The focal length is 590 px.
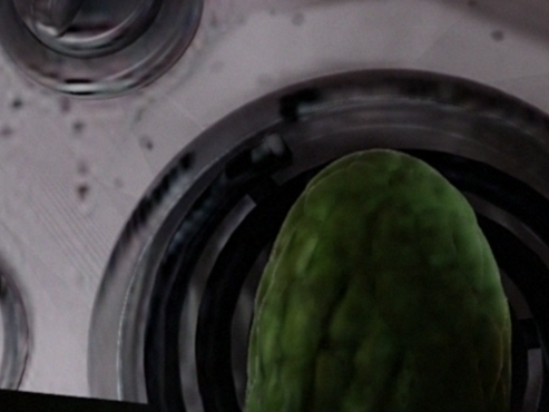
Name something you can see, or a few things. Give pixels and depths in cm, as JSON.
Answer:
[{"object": "green bitter melon", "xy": [402, 326], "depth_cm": 7.6}]

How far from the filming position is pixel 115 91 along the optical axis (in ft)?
0.477

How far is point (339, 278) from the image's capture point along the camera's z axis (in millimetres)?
81

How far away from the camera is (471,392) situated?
0.075m

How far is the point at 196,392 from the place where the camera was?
131 mm

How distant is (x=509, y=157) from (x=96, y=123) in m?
0.099

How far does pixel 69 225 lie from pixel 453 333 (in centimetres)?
9.9

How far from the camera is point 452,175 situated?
0.122m

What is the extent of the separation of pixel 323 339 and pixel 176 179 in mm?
64

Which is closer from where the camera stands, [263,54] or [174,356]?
[174,356]

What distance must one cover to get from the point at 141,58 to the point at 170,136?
0.019 meters

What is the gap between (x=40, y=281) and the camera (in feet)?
0.467

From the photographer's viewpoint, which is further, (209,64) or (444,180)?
(209,64)

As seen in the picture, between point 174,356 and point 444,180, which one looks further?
point 174,356

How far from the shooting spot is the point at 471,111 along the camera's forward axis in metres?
0.130

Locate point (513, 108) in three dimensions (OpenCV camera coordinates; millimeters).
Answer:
(53, -22, 129)

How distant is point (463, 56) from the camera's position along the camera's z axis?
0.144m

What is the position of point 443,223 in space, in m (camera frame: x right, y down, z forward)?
(0.025, 0.003, 0.085)
